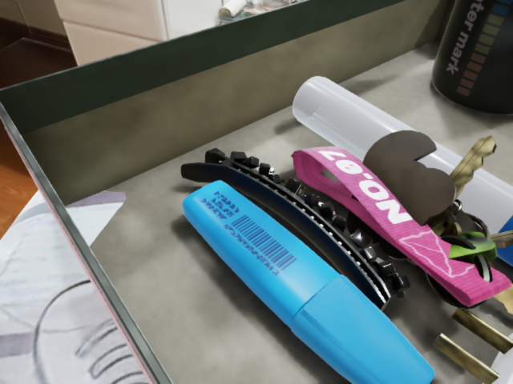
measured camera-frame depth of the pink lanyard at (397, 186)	15 cm
